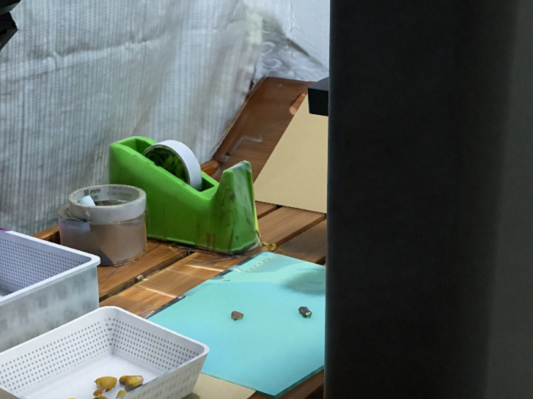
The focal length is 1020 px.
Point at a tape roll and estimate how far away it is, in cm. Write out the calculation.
Position in the image: (125, 209)
Edge pixels: (68, 203), (146, 203)
Apparent span = 146 - 68 = 78 px
Real span ~ 9.0 cm
Depth = focal length * real span / apparent span = 1020 * 9.0 / 78 = 117.7 cm
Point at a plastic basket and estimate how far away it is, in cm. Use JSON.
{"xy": [130, 345], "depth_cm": 94.0}
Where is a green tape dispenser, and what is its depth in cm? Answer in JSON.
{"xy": [217, 209], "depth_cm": 120.9}
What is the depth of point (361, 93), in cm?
71.0
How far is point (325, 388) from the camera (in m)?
0.827
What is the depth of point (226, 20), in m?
1.411
